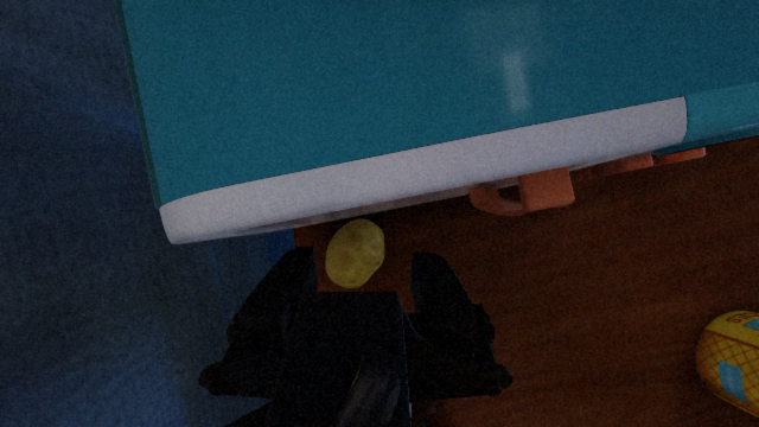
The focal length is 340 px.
left or right for the yellow toy potato at 346,266 Left.
What lateral correction lines the TCP up with the spot at 712,400? 0.244 m right.
Do you know how far the fingertips are from the spot at 61,227? About 0.167 m.
In image space from the wrist cam, does the gripper go up or down toward the spot at 712,400? Down.
The spot at 522,389 sideways from the fingers: how far? 0.108 m right.
